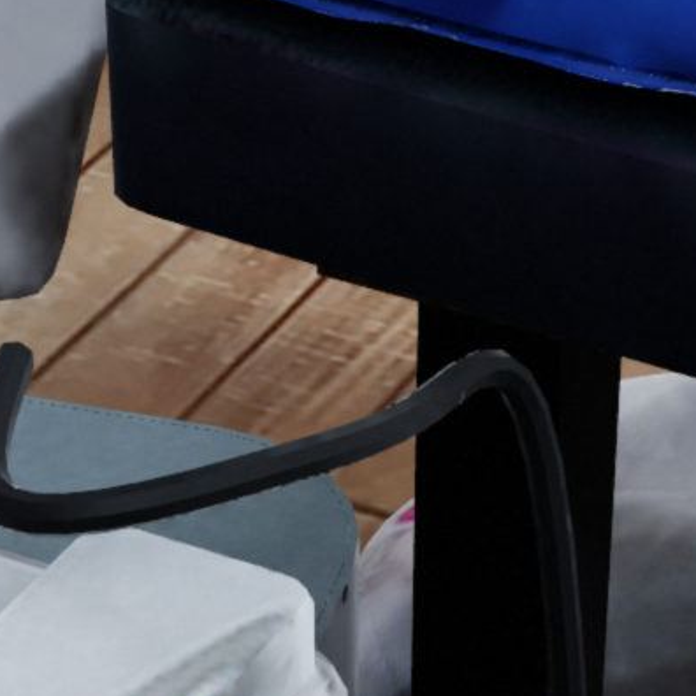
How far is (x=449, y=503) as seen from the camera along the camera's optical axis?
778mm

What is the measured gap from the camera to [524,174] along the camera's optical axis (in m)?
0.679

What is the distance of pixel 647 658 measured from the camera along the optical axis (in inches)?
50.50

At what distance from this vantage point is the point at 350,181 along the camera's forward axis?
0.699m

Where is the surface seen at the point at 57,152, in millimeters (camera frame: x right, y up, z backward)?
(-64, 43, -773)

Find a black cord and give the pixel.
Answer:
[549,484]

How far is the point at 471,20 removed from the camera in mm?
677

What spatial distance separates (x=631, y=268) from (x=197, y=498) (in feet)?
0.631

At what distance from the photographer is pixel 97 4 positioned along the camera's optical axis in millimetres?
791

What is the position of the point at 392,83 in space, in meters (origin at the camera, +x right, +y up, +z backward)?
(0.009, 0.051, -0.685)

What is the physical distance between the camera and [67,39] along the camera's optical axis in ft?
2.561

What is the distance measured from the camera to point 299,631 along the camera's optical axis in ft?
1.665

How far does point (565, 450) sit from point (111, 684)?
11.13 inches

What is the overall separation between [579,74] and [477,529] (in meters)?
0.146
